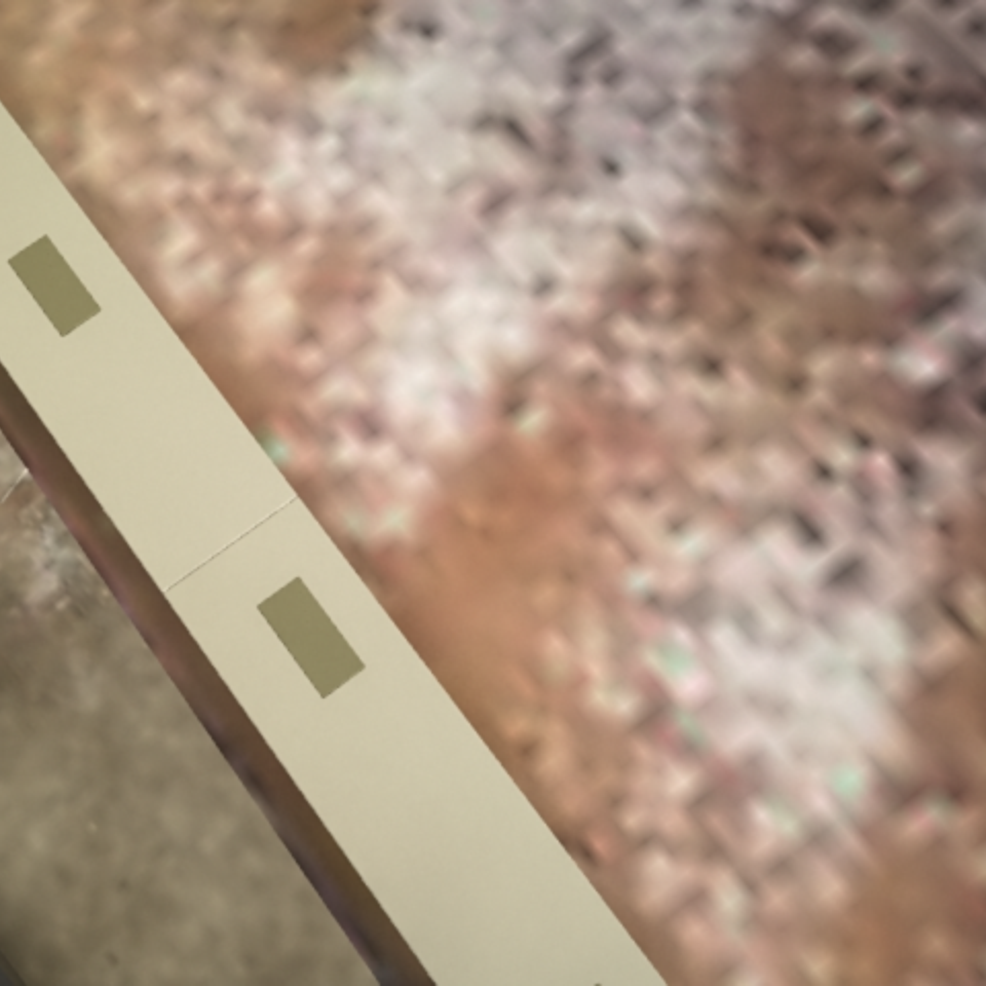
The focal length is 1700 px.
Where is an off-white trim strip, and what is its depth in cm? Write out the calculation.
Pixel: (315, 662)
Opposite edges: (131, 550), (264, 450)
Size in the image = sqrt((264 - 131)^2 + (550 - 450)^2) = 166 px
Physical size: about 1.3 cm
Distance = focal length * physical size / size in the image = 1700 * 1.3 / 166 = 13.3 cm
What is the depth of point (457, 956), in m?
0.120
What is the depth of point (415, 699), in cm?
12.7
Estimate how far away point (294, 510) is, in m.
0.133
